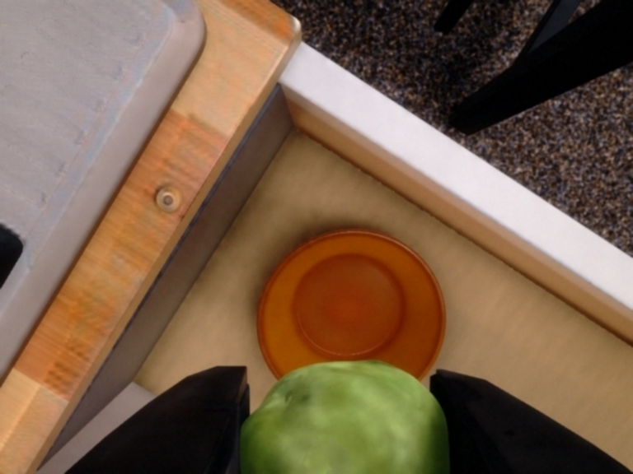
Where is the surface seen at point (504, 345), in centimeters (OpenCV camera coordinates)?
(9.1, 5.3, 22.9)

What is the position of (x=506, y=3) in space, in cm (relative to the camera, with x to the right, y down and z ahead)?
(25.7, -31.6, 64.0)

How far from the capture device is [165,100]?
4.94 inches

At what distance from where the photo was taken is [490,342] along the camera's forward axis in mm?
229

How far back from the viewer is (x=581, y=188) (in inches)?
25.86

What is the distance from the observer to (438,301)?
0.660ft

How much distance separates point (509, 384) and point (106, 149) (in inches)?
8.16

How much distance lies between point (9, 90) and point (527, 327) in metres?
0.225

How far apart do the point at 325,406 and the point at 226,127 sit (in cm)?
8.9

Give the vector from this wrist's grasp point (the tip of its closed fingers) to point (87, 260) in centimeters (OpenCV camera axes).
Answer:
(-6.9, -2.9, 5.0)

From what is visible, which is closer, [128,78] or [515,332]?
[128,78]

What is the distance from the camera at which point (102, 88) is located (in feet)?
0.391

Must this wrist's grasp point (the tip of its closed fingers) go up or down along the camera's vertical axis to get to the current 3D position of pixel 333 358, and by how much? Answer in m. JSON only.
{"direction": "down", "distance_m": 0.023}

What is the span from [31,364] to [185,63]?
0.316 feet

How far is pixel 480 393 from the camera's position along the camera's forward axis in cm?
7.1

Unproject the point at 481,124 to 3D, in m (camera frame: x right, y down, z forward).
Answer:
(0.202, -0.137, 0.577)

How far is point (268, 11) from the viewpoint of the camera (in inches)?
5.08

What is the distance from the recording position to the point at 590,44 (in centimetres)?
31.6

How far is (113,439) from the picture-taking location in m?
0.056

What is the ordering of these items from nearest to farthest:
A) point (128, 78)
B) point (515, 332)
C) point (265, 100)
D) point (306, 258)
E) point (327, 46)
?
point (128, 78)
point (265, 100)
point (306, 258)
point (515, 332)
point (327, 46)

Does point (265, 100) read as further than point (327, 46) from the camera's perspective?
No

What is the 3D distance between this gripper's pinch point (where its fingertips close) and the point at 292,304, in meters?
0.139

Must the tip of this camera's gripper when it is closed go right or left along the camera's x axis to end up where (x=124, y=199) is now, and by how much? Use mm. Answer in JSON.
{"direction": "left", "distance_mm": 58}

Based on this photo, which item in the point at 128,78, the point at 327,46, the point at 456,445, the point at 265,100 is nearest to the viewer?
the point at 456,445

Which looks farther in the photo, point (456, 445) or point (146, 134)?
point (146, 134)

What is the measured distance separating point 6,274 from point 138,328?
0.174 ft

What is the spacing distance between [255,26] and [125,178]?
0.180 feet
